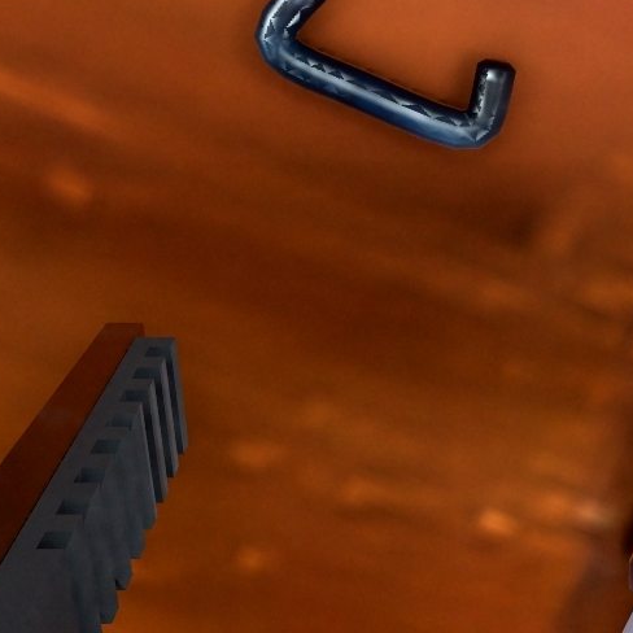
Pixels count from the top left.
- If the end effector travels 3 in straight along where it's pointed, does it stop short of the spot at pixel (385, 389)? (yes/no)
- no
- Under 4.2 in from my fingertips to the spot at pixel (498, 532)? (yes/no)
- yes
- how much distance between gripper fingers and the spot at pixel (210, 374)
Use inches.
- about 2 in
